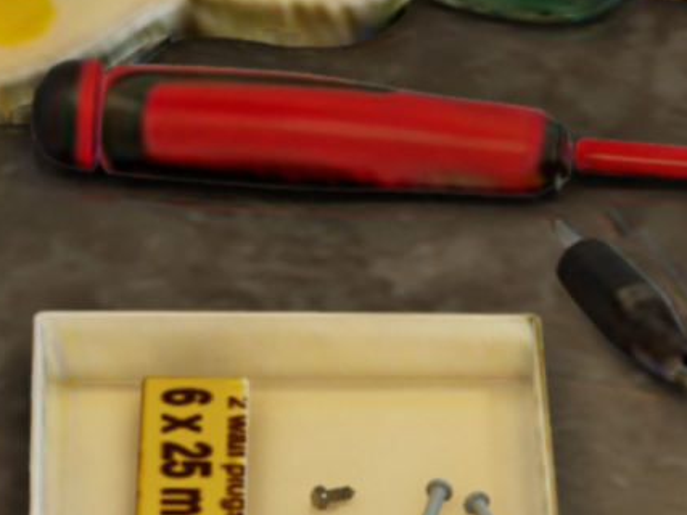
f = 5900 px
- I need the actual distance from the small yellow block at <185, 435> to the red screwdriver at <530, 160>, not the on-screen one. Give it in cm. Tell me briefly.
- Best guess: 8.6 centimeters.
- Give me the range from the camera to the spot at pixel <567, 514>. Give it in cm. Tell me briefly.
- Roughly 93.0 centimeters from the viewpoint.
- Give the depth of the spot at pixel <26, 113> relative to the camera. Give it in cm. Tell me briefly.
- The depth is 99.5 centimeters.
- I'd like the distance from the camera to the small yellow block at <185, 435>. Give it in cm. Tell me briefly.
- Roughly 92.8 centimeters from the viewpoint.
